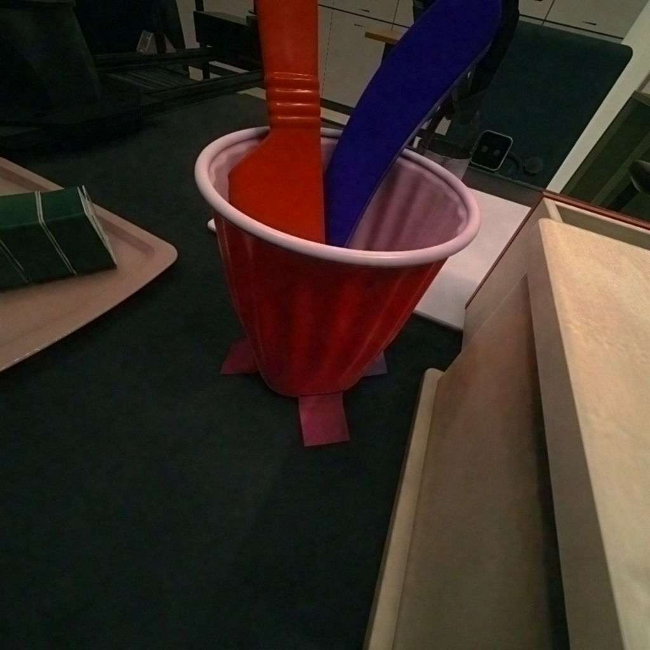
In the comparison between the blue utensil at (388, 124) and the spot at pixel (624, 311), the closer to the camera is the spot at pixel (624, 311).
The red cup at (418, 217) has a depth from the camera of 14.1 cm.
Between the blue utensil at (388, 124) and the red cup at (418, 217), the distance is 4.0 cm.
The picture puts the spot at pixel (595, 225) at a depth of 16.9 cm.
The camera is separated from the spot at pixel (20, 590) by 10.5 cm.
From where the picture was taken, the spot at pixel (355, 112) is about 12.7 cm away.
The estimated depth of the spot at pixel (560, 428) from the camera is 5.9 cm.
